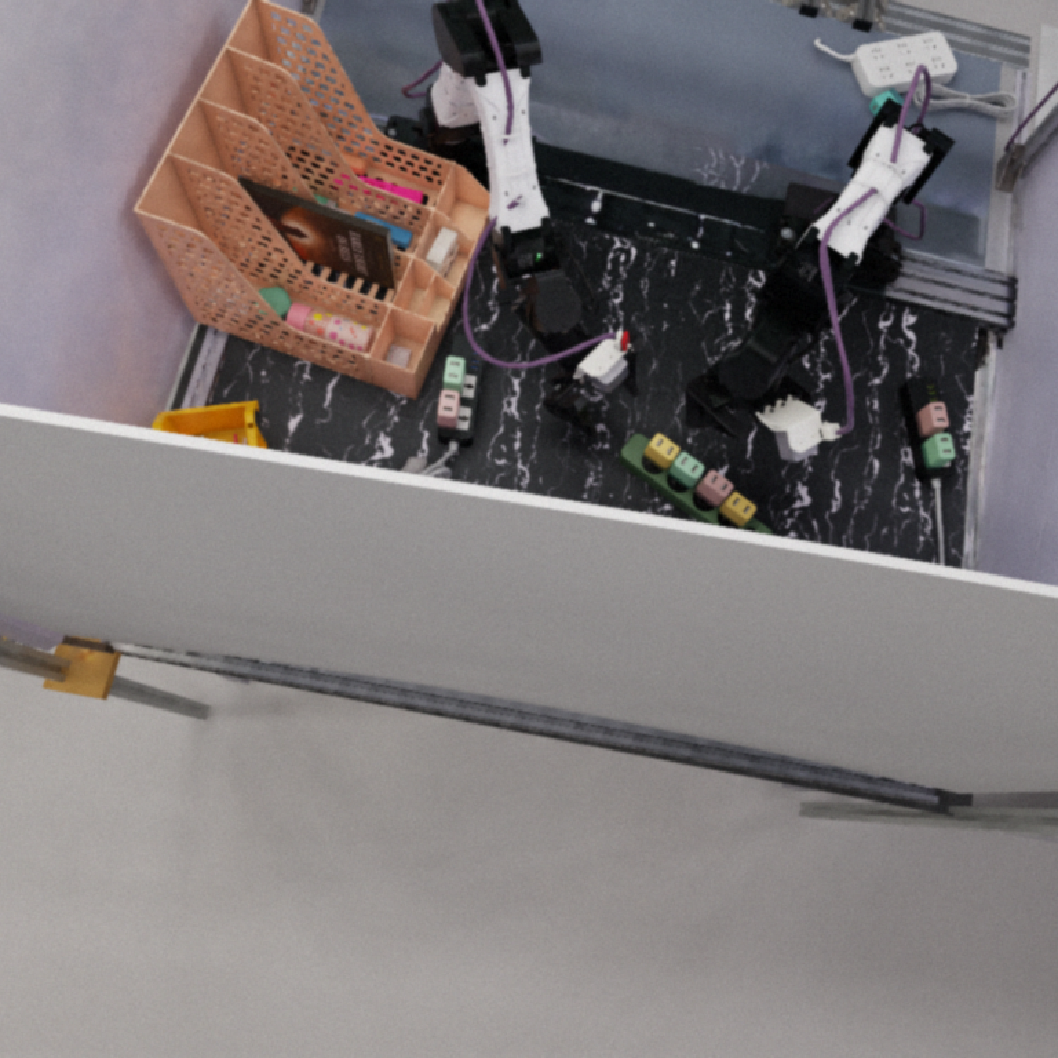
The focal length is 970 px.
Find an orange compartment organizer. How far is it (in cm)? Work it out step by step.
Location: (236, 101)
Opposite edges: (259, 342), (360, 100)
Size in pixels = √((360 - 259)² + (342 - 100)²) = 262 px
Actual size ≈ 36.2 cm
Depth = focal length × actual size / size in pixels = 970 × 36.2 / 262 = 134.0 cm
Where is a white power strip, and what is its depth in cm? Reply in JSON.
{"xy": [889, 57], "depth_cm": 163.3}
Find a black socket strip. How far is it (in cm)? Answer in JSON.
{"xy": [909, 397], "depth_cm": 147.2}
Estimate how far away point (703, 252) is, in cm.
152.2
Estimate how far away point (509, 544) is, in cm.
47.1
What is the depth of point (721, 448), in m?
1.437
